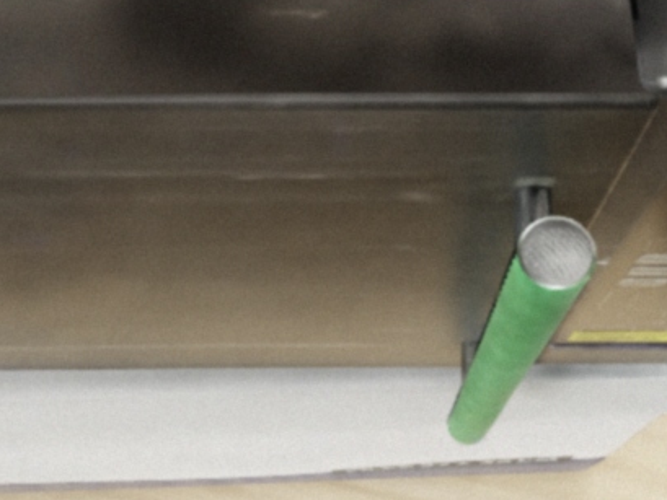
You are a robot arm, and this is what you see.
how far point column 388, row 375 from point column 225, row 232
Report lengths in cm. Leave out the unit. -> 18.3
Please compute the straight-line distance between point column 653, row 93 and point column 390, row 269. Report lengths in cm. Leave out the unit. -> 11.0
What is the true 3D distance from point column 658, row 126 to point column 573, row 364 (cm)? Leave out the unit. -> 22.9
